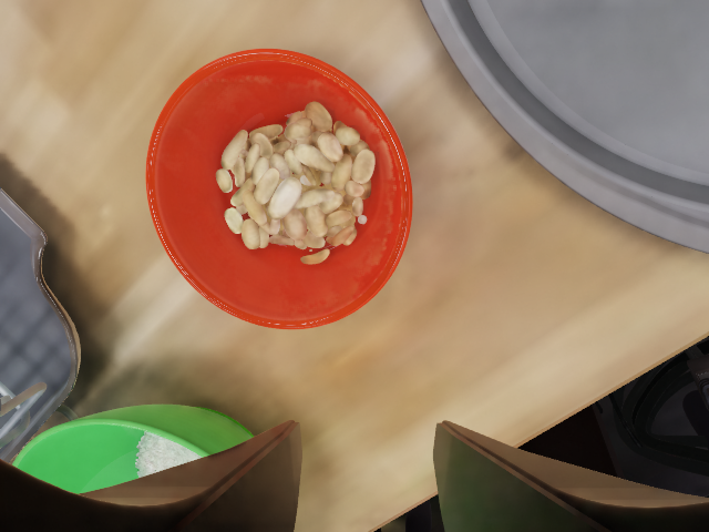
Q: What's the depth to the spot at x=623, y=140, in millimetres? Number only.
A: 221
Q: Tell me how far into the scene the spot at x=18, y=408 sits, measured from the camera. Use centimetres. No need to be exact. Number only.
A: 27
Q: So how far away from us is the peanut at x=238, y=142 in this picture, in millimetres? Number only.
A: 238
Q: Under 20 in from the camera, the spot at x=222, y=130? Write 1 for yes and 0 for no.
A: 1
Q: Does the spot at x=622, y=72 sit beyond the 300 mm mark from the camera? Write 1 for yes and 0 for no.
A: 0
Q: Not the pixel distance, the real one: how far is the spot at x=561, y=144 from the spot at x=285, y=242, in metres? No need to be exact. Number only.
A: 0.13
